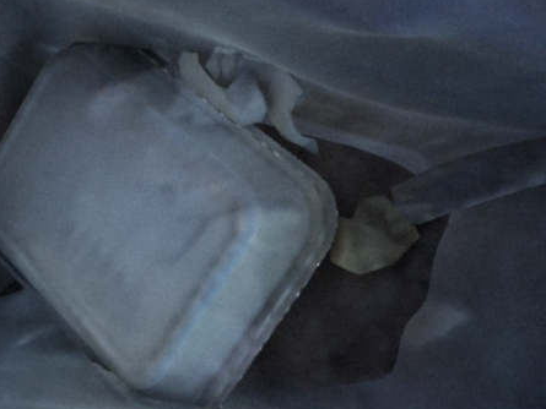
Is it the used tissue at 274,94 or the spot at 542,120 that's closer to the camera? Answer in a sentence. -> That's the spot at 542,120.
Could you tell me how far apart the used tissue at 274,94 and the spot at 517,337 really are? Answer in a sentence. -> My estimate is 18.3 cm.
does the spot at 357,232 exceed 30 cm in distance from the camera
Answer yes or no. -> yes
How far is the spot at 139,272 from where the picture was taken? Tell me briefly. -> About 47.2 cm.
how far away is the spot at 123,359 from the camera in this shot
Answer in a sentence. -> It's 46.7 cm away.
